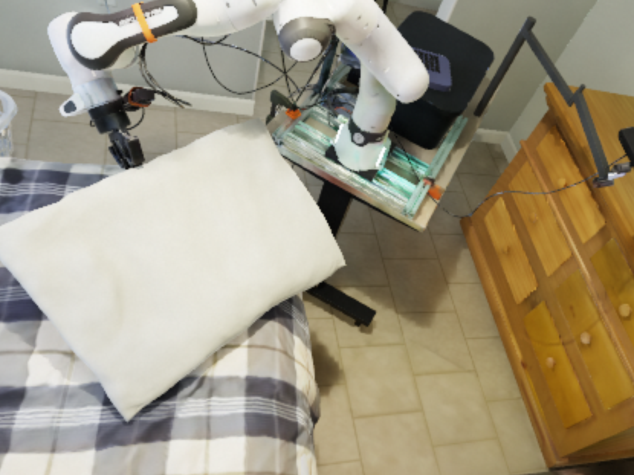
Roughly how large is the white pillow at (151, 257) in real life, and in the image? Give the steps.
Physical size ≈ 69.4 cm
Edges: (55, 327), (286, 161)
Size in pixels = √((286 − 55)² + (327 − 161)²) = 284 px
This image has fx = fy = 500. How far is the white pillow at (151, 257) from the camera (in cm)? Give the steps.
Distance = focal length × physical size / size in pixels = 500 × 69.4 / 284 = 122.2 cm
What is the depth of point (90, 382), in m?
1.098
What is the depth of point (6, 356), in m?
1.072
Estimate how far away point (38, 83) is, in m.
2.347
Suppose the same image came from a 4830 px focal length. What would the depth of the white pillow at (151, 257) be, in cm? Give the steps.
Distance = focal length × physical size / size in pixels = 4830 × 69.4 / 284 = 1180.3 cm
